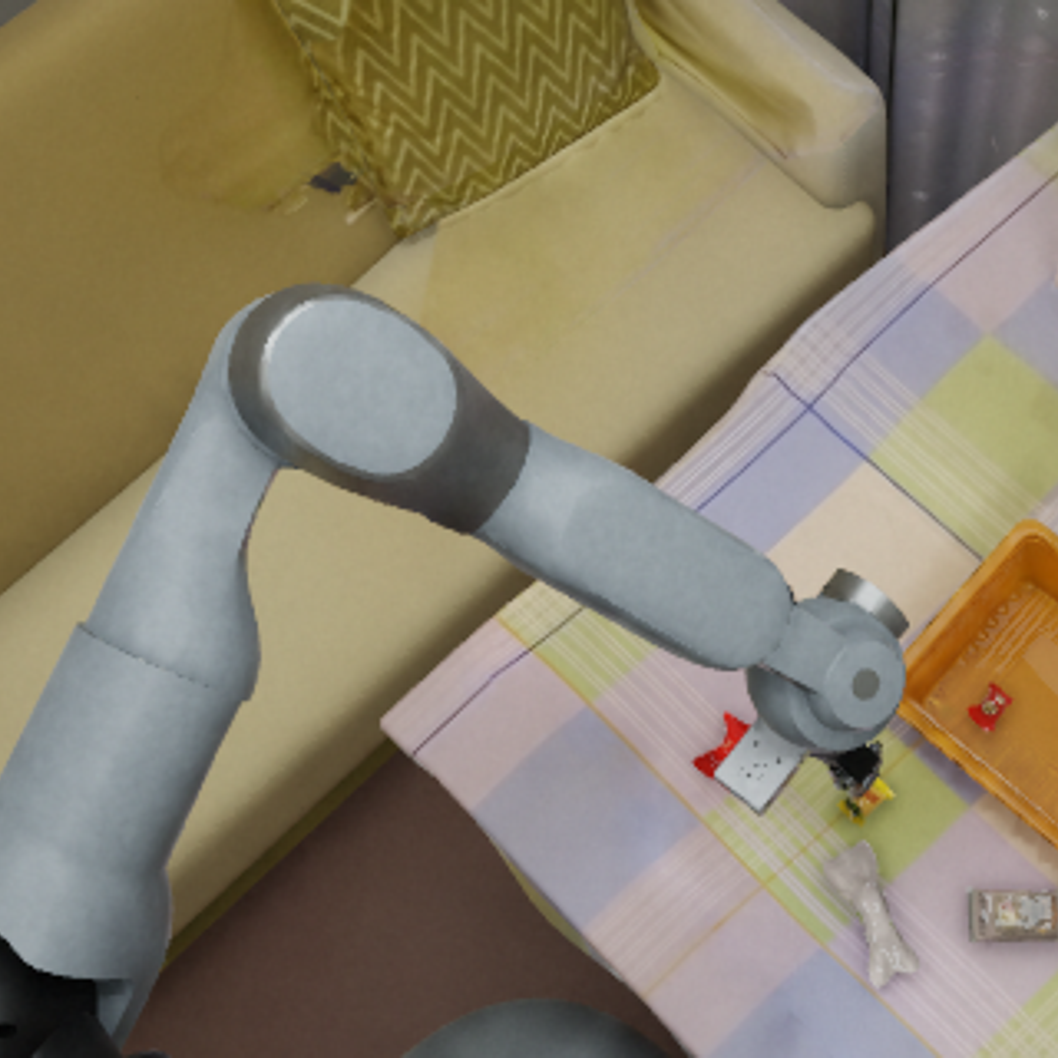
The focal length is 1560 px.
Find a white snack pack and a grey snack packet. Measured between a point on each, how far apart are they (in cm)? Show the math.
White snack pack: at (877, 927), depth ≈ 123.9 cm
Grey snack packet: at (993, 904), depth ≈ 124.0 cm
Gap across the image ≈ 9.4 cm
Depth gap = 124.0 - 123.9 = 0.1 cm
Total distance = sqrt(gap across the image^2 + depth gap^2) = sqrt(9.4^2 + 0.1^2) = 9.4 cm
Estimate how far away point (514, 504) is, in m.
0.821
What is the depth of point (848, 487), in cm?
139.5
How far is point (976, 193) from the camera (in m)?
1.487
